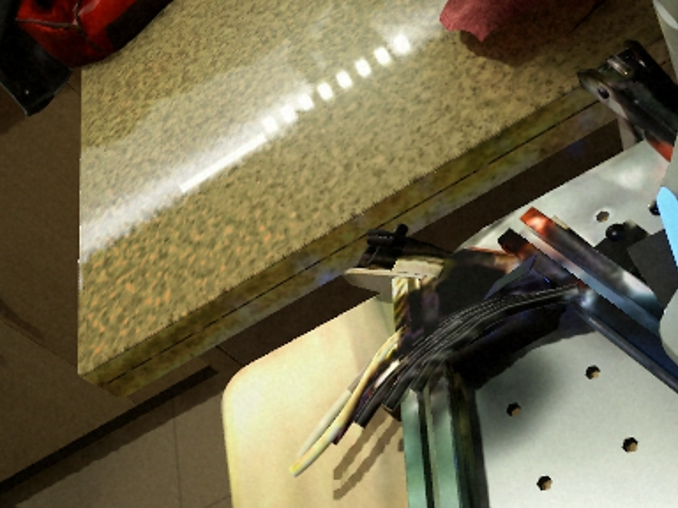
How much deeper does the surface at (150, 221) sit in the image than the surface at (558, 500), in millimeters? Tell me briefly. 269 mm.
Give me the range from the camera to the surface at (76, 210). In millimeters, please. Answer in a sentence. The surface at (76, 210) sits about 1281 mm away.
Is the surface at (30, 0) at less than 390 mm from the camera? no
Is the surface at (662, 457) less than 900 mm from the camera? yes
What's the depth of the surface at (440, 99) in this frame, in millimeters? Tell me briefly. About 540 mm from the camera.
Work out how far the surface at (255, 57) is from the camera's viewpoint. In millimeters, please. Tell me briefly. 685 mm from the camera.
